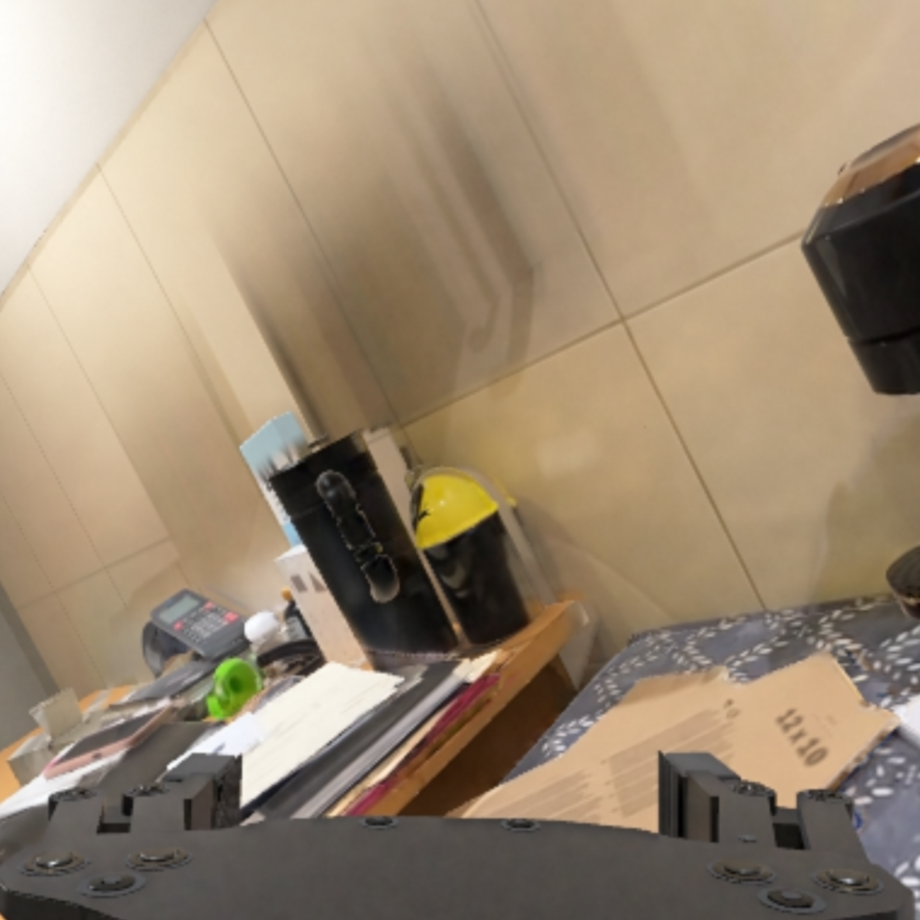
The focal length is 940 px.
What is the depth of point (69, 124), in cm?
117.6
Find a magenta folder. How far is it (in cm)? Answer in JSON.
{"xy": [437, 727], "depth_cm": 73.8}
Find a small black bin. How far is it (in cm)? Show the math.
Location: (497, 596)
Edges: (461, 532), (511, 634)
Size in pixels = sqrt((511 - 461)**2 + (634 - 532)**2) = 114 px
Actual size ~ 10.5 cm
Distance = focal length * actual size / size in pixels = 940 * 10.5 / 114 = 86.6 cm
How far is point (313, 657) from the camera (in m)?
1.166
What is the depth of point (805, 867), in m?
0.098
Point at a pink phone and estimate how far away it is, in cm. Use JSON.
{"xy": [124, 729], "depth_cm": 111.7}
